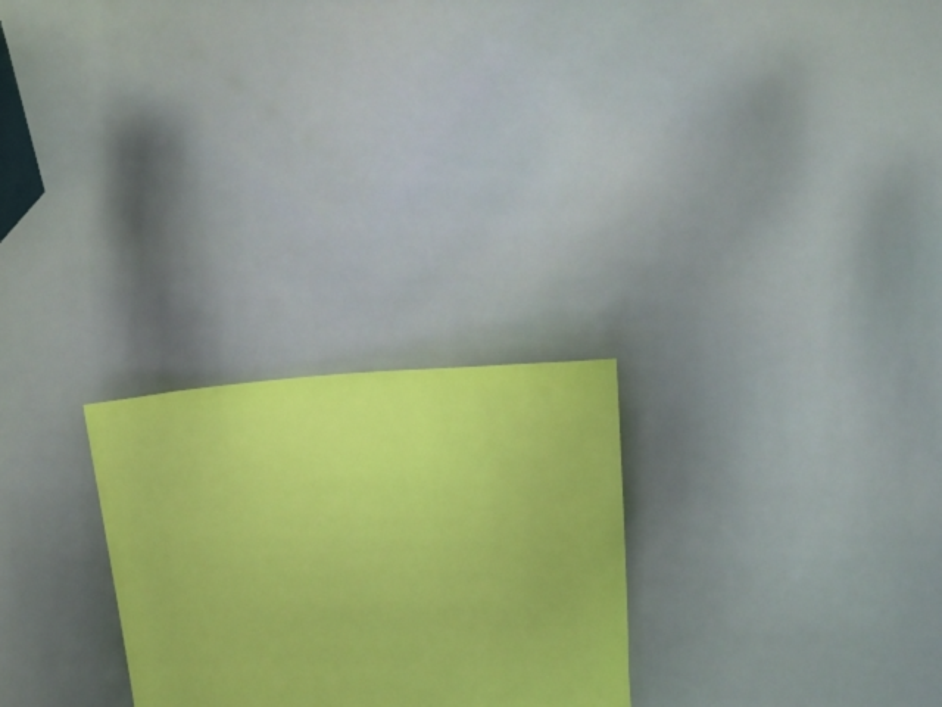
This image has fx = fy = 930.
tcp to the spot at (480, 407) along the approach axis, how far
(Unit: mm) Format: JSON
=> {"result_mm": 16}
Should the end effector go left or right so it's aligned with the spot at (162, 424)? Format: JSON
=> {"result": "left"}
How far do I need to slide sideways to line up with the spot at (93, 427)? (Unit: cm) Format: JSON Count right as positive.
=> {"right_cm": -5.6}
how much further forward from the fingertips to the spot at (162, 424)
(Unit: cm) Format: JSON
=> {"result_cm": 1.2}
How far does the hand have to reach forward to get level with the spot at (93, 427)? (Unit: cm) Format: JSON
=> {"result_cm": 1.0}
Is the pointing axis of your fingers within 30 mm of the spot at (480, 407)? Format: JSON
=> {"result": false}
